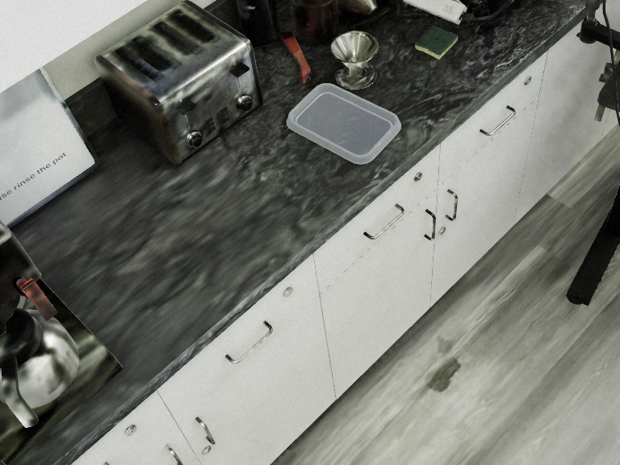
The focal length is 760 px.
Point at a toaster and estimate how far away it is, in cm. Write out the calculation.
Position in the image: (198, 101)
Edges: (145, 25), (223, 133)
Apparent size = √((223 − 145)² + (133 − 25)²) = 133 px
True size ≈ 28.1 cm
Distance from the camera = focal length × true size / apparent size = 760 × 28.1 / 133 = 160.6 cm
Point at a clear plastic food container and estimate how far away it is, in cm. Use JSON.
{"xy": [332, 127], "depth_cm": 166.5}
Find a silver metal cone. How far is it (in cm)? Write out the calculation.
Position in the image: (351, 43)
Edges: (354, 31), (354, 90)
Apparent size = 90 − 31 = 59 px
True size ≈ 13.1 cm
Distance from the camera = focal length × true size / apparent size = 760 × 13.1 / 59 = 168.7 cm
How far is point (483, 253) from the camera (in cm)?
232.9
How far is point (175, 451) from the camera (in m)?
1.583
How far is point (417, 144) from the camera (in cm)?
161.4
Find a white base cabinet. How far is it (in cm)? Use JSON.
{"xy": [466, 210], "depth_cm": 202.2}
